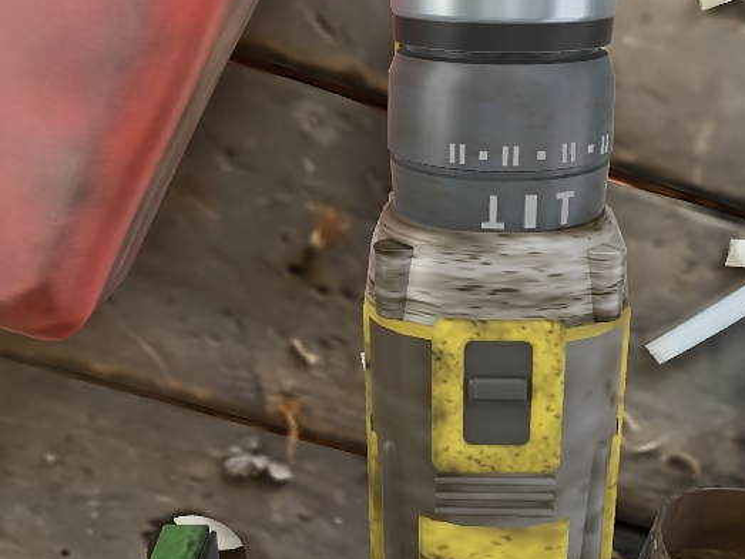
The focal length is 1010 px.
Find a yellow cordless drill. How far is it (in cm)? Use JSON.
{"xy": [524, 226], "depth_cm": 18.3}
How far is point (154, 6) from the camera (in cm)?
30.0
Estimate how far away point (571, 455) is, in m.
0.199
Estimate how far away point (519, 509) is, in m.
0.201
